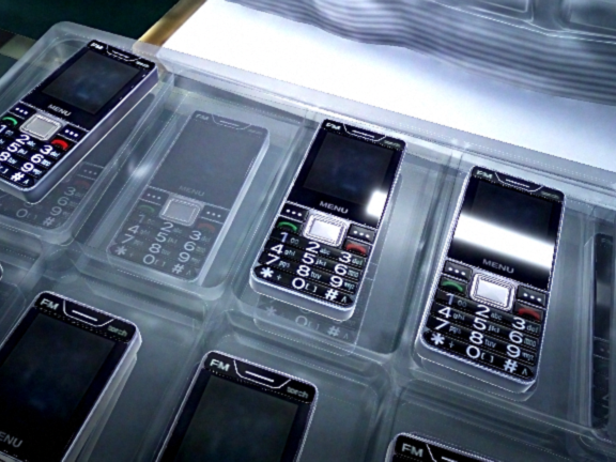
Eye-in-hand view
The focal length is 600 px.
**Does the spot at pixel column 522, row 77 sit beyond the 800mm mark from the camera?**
no

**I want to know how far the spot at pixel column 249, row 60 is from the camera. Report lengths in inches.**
Its depth is about 16.9in.

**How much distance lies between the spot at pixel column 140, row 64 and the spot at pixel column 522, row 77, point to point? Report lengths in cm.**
~25.7cm

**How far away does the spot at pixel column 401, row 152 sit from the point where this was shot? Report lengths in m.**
I'd estimate 0.334m.

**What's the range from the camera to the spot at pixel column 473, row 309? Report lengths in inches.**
I'd estimate 10.9in.

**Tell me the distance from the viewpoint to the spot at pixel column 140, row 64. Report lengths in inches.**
It's about 14.1in away.

